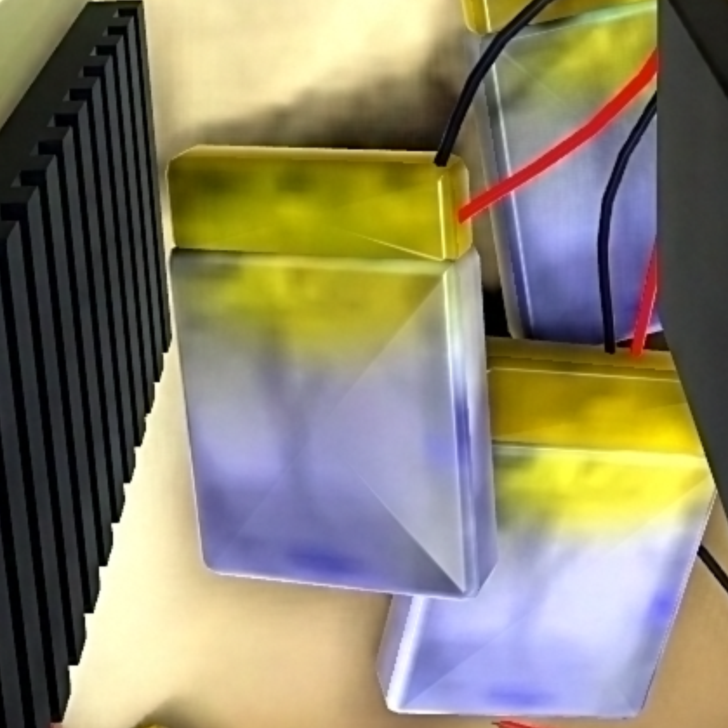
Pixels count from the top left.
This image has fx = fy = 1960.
the camera and the point at <197, 162> less than 2 inches apart?
A. No
B. Yes
A

Is the point at <153, 87> nearer to the camera than the point at <652, 690>, or the other way round?
A. the point at <153, 87>
B. the point at <652, 690>
A

Quick one: depth of the point at <129, 169>?
A. 4.0 inches
B. 1.2 inches
C. 2.2 inches
D. 7.3 inches
A

Range to the point at <261, 171>?
A. 7.5 inches
B. 4.8 inches
C. 11.9 inches
B

What's the range from the camera to the point at <711, 428>?
A. 6.4 inches
B. 11.1 inches
C. 3.7 inches
C

distance from camera to the point at <461, 329>?
A. 7.6 inches
B. 19.4 inches
C. 12.1 inches
D. 4.7 inches
D

